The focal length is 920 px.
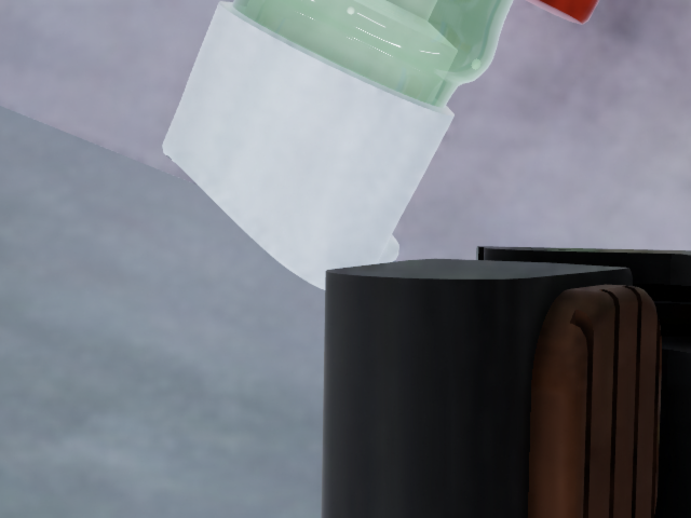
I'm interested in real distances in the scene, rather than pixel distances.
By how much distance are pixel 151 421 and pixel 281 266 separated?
142 millimetres

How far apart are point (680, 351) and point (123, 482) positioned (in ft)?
0.388

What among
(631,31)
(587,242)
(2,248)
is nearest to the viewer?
(2,248)

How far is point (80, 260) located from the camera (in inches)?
9.65

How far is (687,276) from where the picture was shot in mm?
65

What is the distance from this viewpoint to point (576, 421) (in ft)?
0.152

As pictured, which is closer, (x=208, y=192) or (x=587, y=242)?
(x=208, y=192)

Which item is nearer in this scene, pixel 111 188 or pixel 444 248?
pixel 111 188

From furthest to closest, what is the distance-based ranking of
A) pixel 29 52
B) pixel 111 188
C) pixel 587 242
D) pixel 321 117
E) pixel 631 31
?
pixel 587 242
pixel 631 31
pixel 29 52
pixel 111 188
pixel 321 117

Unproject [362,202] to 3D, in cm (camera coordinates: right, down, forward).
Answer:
(0.3, -0.9, 14.1)

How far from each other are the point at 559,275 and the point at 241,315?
215 mm

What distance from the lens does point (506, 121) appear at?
39.0 centimetres

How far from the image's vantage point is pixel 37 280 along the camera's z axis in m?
0.222

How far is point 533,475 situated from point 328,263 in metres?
0.098

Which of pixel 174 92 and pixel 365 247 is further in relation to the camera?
pixel 174 92

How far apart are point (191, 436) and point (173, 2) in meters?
0.220

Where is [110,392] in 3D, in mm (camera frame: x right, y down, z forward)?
(-48, 27, 188)

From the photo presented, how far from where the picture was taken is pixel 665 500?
0.220 ft

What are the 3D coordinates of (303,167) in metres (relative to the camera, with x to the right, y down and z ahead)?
(-0.006, -0.013, 0.136)

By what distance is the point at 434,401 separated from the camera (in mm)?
44

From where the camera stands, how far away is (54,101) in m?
0.362

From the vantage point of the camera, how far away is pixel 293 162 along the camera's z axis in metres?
0.135
